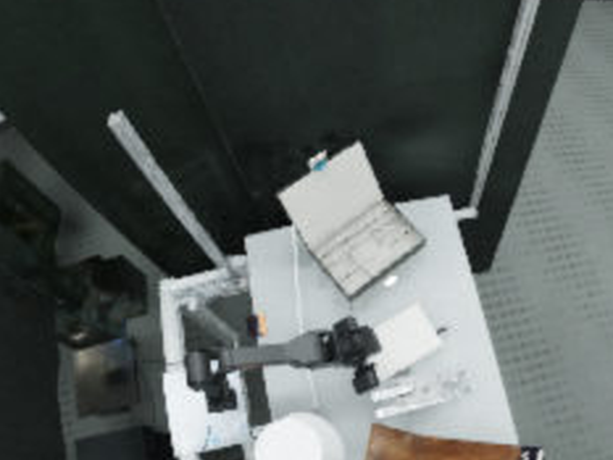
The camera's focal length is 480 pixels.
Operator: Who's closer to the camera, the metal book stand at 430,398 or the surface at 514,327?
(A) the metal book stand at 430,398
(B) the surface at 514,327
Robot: (A)
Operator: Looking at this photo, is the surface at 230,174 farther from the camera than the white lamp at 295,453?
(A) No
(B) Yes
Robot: (B)
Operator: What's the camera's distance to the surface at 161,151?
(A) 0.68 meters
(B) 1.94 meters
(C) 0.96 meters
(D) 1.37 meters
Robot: (D)
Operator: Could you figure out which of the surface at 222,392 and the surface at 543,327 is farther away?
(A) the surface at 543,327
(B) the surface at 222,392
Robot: (A)
